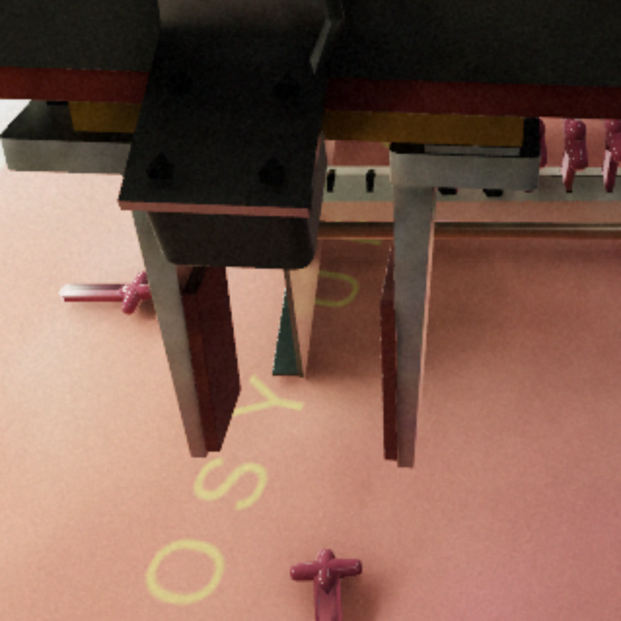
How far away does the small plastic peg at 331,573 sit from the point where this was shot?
263 millimeters
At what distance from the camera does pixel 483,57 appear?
171 millimeters
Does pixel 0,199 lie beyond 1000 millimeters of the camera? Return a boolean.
False
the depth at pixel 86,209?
393 millimeters
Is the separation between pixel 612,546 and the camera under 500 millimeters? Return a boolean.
True
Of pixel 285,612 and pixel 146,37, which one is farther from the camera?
Pixel 285,612
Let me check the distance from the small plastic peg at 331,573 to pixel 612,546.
72 millimeters
